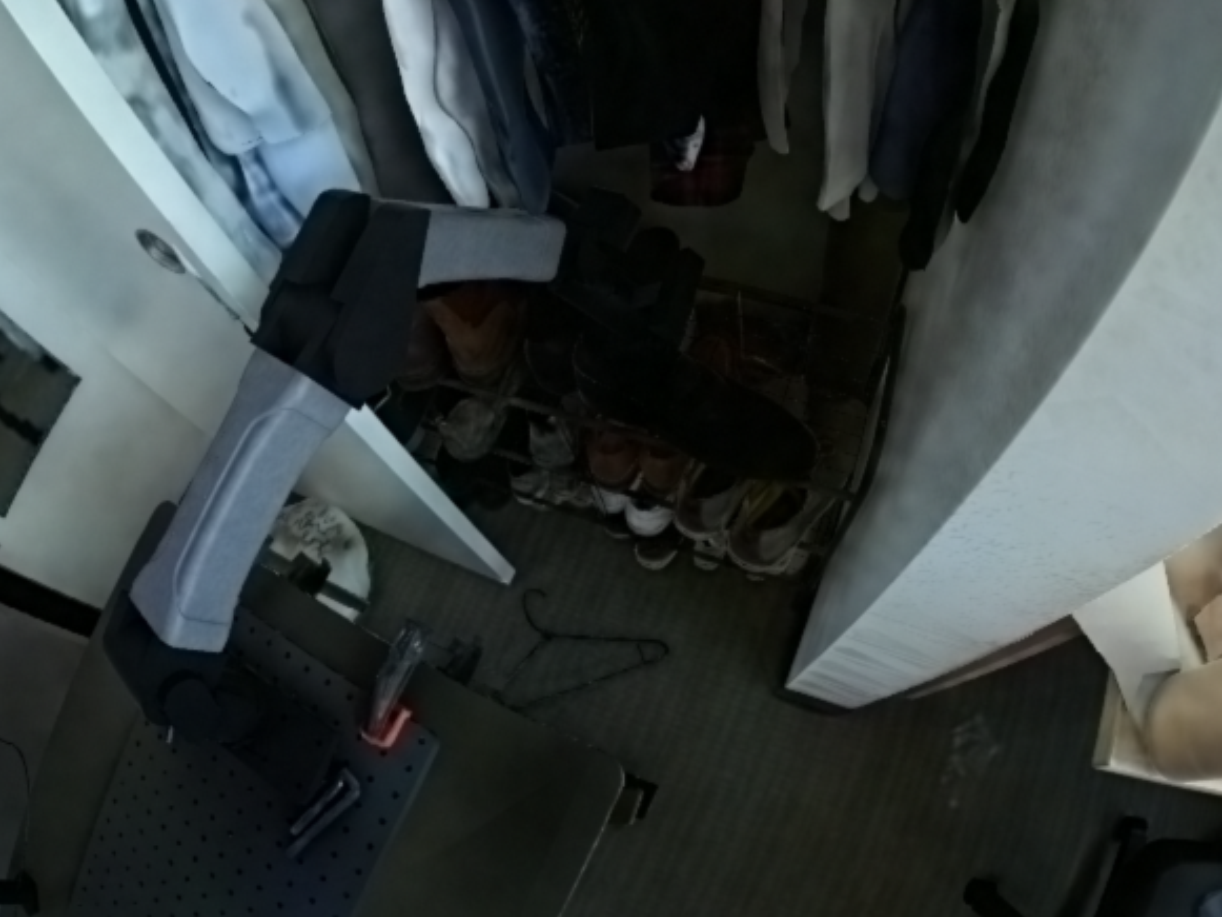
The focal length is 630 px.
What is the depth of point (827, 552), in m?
0.858
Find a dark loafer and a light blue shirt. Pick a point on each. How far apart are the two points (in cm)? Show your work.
Dark loafer: pixel (749, 417), depth ~ 70.5 cm
Light blue shirt: pixel (245, 83), depth ~ 38.4 cm
Gap across the image ~ 52.2 cm
Depth gap = 70.5 - 38.4 = 32.1 cm
Distance = sqrt(gap across the image**2 + depth gap**2) = sqrt(52.2**2 + 32.1**2) = 61.3 cm
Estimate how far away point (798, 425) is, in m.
0.690
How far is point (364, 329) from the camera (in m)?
0.358
